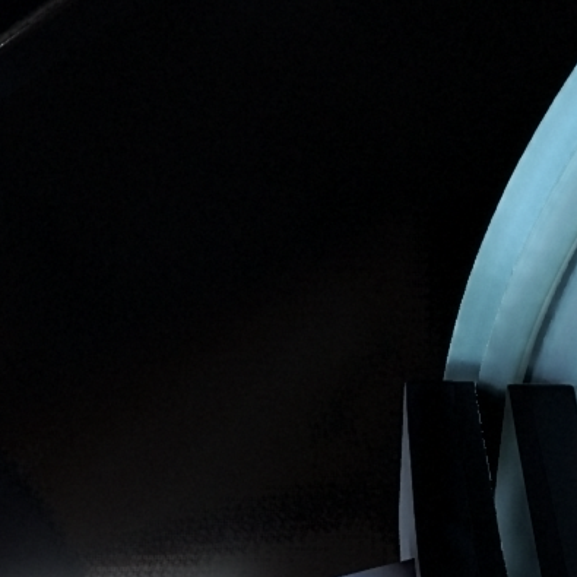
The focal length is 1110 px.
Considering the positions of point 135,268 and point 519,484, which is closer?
point 519,484

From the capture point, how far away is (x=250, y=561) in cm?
22.2

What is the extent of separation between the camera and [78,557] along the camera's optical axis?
247 mm

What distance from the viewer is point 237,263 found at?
0.188m

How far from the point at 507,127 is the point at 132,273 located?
76mm

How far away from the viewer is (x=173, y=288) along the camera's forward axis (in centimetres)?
19.7

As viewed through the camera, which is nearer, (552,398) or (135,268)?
(552,398)

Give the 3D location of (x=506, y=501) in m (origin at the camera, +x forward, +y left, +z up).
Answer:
(0.112, -0.022, -0.022)

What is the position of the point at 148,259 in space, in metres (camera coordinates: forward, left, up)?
(0.196, 0.024, 0.005)

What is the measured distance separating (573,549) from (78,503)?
0.162 metres

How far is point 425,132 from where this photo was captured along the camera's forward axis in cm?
16.1

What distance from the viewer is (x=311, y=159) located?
172mm

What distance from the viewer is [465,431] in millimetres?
107

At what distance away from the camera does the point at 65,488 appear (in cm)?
23.7

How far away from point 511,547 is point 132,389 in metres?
0.119

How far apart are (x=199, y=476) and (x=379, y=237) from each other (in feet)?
0.231

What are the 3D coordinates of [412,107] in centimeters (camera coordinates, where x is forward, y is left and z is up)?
(16.1, -1.8, 2.6)

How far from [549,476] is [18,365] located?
14.7 centimetres

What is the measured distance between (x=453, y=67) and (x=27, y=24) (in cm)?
7.1

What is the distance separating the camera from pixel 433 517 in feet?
0.321
